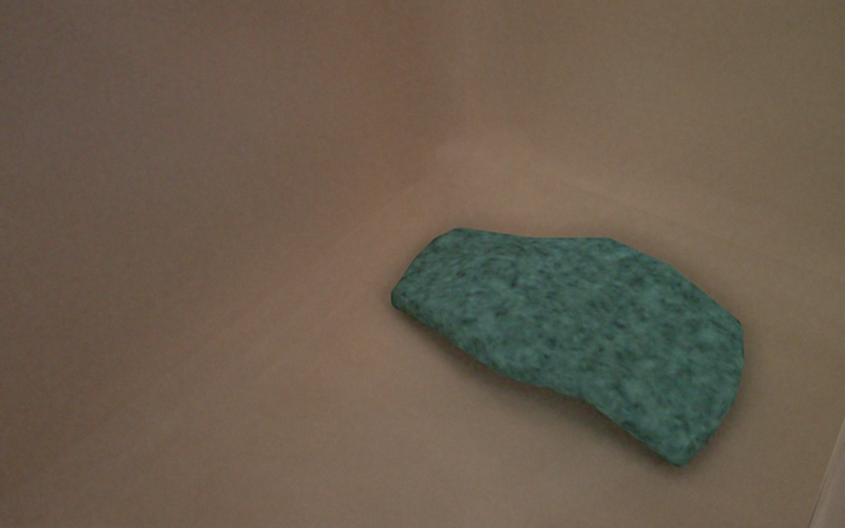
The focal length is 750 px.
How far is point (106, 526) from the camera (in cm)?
16.5
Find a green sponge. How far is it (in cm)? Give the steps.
Location: (607, 290)
Edge pixels: (432, 239), (735, 398)
Apparent size = sqrt((735 - 432)**2 + (398 - 239)**2) = 342 px
Real size ~ 9.5 cm
Distance = focal length * real size / apparent size = 750 * 9.5 / 342 = 20.8 cm
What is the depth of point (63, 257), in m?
0.16
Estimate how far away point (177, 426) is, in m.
0.18
